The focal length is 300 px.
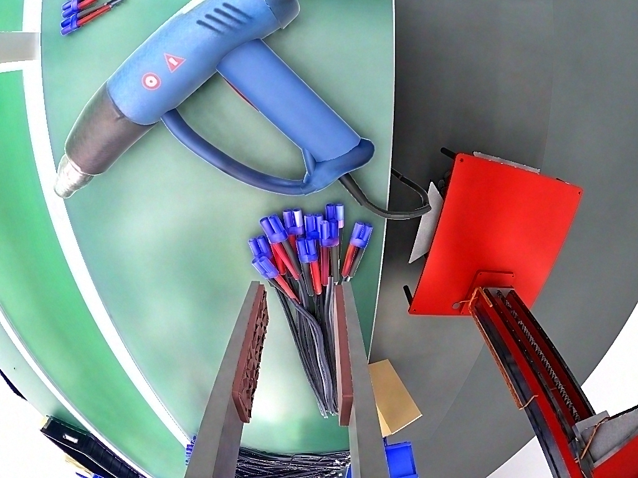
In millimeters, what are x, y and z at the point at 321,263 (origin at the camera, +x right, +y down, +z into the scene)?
(2, 24, 291)

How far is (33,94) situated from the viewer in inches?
8.10

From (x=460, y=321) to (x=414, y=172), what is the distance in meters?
0.835

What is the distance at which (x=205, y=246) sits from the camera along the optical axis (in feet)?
0.982

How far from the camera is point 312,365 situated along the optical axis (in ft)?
1.252

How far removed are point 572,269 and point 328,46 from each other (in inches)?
69.21

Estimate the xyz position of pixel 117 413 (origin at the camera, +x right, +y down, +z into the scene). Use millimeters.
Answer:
(-510, 442, 542)

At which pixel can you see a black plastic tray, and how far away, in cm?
(77, 440), 59.9 cm

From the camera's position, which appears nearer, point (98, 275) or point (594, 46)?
point (98, 275)

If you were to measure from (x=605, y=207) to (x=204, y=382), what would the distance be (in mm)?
1845

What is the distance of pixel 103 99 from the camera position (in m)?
0.160

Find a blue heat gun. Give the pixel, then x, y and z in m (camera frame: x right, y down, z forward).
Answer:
(108, 134), at (-0.157, -0.079, 0.175)

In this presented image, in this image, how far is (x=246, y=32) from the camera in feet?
0.520

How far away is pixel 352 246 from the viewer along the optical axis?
0.289m

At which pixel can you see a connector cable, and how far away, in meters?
(260, 264), 0.285 meters

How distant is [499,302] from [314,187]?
90.8 centimetres

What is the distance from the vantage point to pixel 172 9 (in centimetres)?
18.7

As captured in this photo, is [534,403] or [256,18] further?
[534,403]

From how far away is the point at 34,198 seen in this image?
0.277m

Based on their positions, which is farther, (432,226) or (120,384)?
(432,226)
